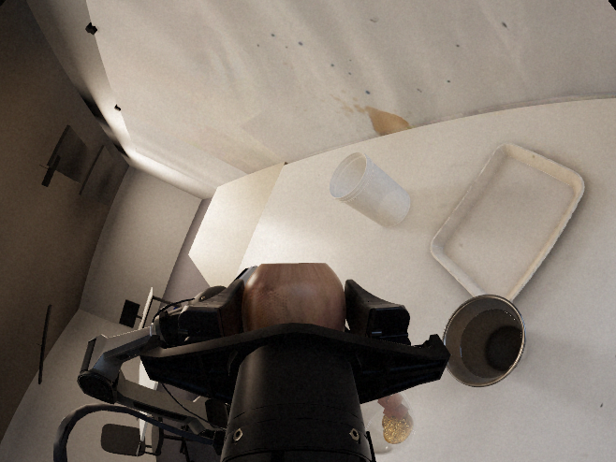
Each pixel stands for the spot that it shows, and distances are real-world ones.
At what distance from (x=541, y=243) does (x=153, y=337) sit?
437mm

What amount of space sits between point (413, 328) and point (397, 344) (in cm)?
32.4

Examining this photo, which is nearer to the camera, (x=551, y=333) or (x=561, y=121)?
(x=551, y=333)

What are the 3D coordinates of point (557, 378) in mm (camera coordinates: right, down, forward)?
(300, 169, 193)

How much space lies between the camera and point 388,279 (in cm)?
49.2

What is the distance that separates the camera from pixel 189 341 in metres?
0.123

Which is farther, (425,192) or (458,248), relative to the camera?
(425,192)

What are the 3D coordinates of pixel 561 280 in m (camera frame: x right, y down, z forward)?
(0.327, 0.059, 0.240)

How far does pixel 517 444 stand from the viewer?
0.614 ft

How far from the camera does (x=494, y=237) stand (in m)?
0.346

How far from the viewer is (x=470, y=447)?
0.762 ft

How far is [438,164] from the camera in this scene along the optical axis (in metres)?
0.495

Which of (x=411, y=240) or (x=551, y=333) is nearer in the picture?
(x=551, y=333)

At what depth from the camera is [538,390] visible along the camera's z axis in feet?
0.673

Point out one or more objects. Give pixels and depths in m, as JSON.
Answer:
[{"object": "silver metal cup", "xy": [496, 339], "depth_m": 0.222}, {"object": "frosted plastic cup", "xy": [387, 201], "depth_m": 0.482}, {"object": "white tray", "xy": [513, 193], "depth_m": 0.339}]

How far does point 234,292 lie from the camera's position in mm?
171

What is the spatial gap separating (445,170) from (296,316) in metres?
0.452

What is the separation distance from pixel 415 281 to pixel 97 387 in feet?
1.835
